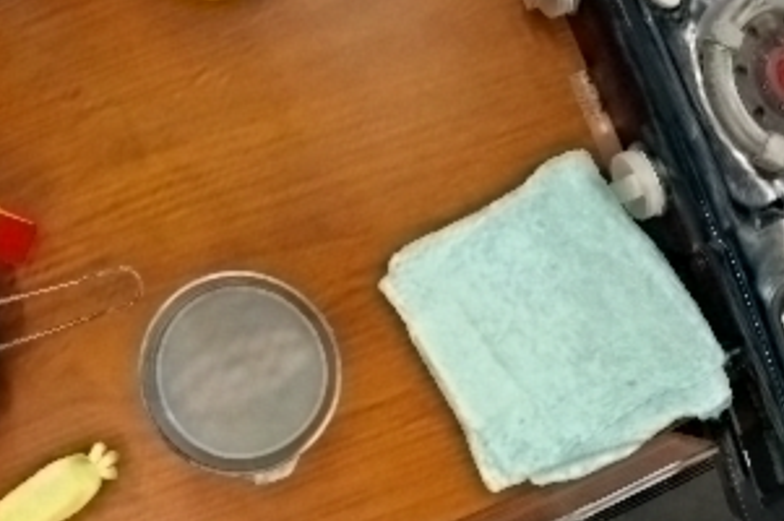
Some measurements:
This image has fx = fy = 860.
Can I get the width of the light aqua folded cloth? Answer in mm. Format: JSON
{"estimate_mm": 106}

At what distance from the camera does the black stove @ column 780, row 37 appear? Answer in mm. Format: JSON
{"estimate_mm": 343}

